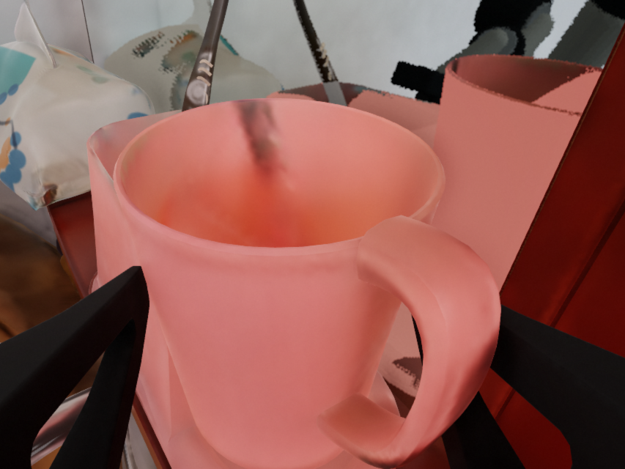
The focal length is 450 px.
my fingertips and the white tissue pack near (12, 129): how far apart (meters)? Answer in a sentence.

Measured at the fingertips, my distance to the white tissue pack near (12, 129) is 0.276 m.

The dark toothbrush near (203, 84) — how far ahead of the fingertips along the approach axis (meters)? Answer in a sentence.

In the gripper's forward direction, the gap from the tips to the dark toothbrush near (203, 84) measures 0.112 m.

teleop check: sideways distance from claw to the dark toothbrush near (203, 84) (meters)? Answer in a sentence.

The arm's lateral step to align the jaws with the dark toothbrush near (203, 84) is 0.031 m left.

